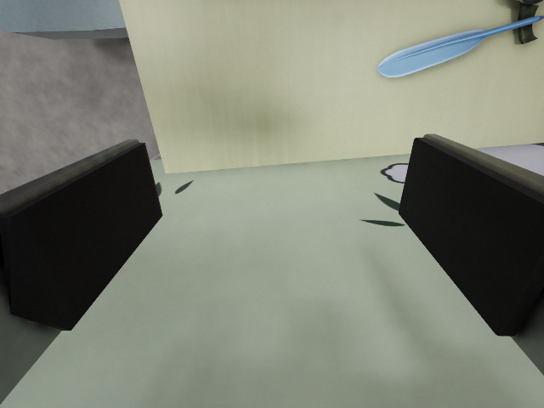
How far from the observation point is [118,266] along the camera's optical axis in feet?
0.243

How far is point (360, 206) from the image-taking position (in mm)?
256

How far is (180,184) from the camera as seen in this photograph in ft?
1.206

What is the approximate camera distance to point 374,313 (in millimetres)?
144

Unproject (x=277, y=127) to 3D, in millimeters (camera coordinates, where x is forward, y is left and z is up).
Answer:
(379, -8, 109)

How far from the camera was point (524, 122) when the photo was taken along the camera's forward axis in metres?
0.364

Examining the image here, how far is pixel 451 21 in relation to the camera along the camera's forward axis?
0.319 meters

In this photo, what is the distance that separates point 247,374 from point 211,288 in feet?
0.210

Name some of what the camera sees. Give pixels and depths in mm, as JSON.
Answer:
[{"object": "blue quill pen", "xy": [410, 56], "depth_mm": 330}]

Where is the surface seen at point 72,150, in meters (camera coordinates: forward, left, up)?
(1.175, 0.877, 0.237)

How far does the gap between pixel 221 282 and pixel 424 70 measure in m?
0.359

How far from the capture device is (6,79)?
1.061 metres

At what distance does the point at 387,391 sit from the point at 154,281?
15.1 cm

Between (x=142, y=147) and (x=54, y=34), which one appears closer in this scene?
(x=142, y=147)

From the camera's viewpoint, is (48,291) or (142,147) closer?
(48,291)

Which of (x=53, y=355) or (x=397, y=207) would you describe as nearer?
(x=53, y=355)

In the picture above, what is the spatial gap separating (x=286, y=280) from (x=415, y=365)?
80 millimetres

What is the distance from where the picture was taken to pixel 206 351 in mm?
132
